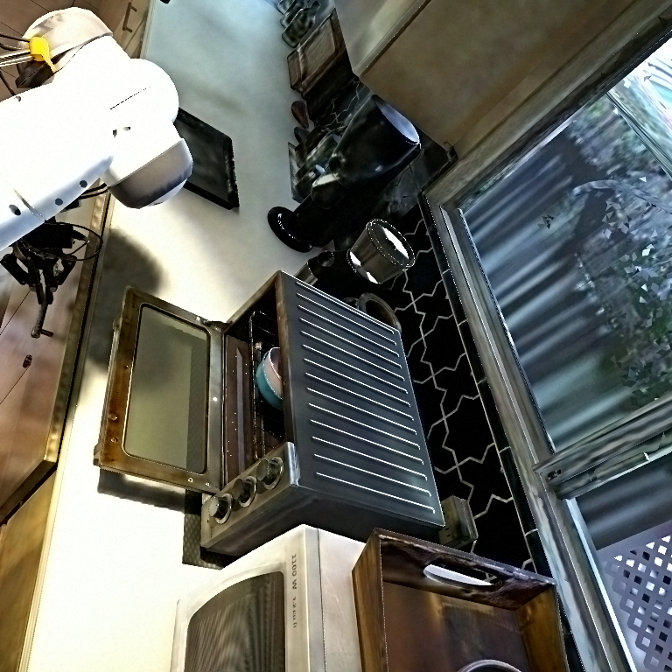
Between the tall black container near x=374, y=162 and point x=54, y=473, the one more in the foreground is point x=54, y=473.
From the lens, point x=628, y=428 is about 102.6 cm away.
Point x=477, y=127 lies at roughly 151.9 cm from the camera.
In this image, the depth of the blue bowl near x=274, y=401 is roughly 101.3 cm.
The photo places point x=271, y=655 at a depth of 66.0 cm.
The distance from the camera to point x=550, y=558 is 99.1 cm.
